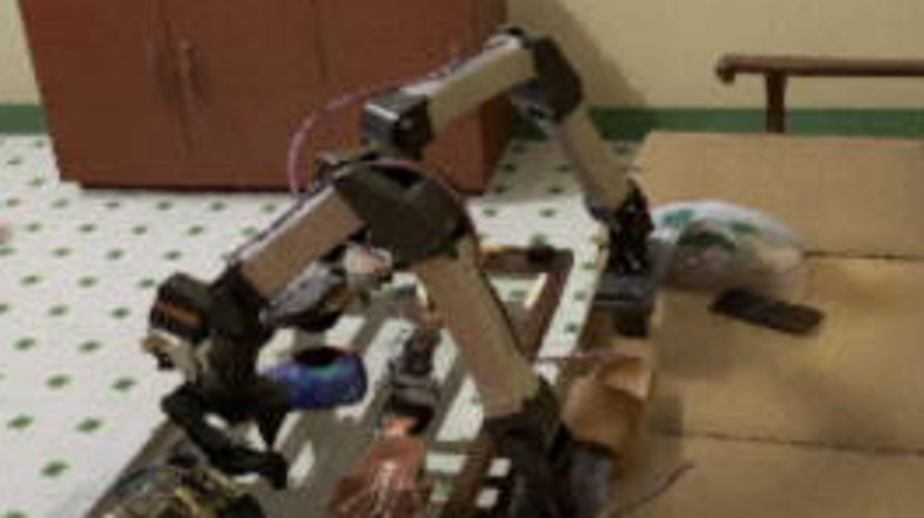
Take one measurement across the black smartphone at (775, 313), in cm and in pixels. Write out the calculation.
Physical span: about 17.1 cm
Edges: (718, 298), (815, 324)
Apparent span = sqrt((815 - 718)^2 + (324 - 298)^2) = 100 px
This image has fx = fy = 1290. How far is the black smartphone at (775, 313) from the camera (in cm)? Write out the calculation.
Depth = focal length * physical span / apparent span = 1290 * 17.1 / 100 = 220.6 cm
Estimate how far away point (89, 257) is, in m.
3.216
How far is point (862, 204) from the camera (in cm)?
245.5
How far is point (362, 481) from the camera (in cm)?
153.8
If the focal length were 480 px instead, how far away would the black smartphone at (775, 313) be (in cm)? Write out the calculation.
Depth = focal length * physical span / apparent span = 480 * 17.1 / 100 = 82.1 cm
